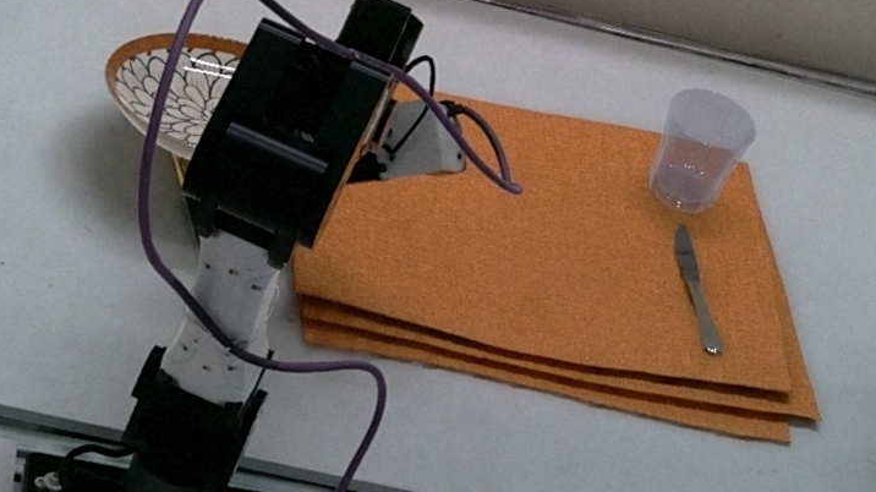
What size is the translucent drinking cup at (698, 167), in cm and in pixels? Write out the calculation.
True span ≈ 11.4 cm
Endpoints: (686, 211), (720, 93)
Span in pixels = √((720 − 686)² + (211 − 93)²) = 123 px
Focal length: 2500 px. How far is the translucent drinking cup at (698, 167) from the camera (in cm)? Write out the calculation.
Distance = focal length × true span ÷ span in pixels = 2500 × 11.4 ÷ 123 = 231.7 cm
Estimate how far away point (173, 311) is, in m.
2.00
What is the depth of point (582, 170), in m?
2.32
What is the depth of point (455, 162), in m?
1.97
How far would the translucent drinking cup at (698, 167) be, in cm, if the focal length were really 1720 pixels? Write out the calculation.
Distance = focal length × true span ÷ span in pixels = 1720 × 11.4 ÷ 123 = 159.4 cm
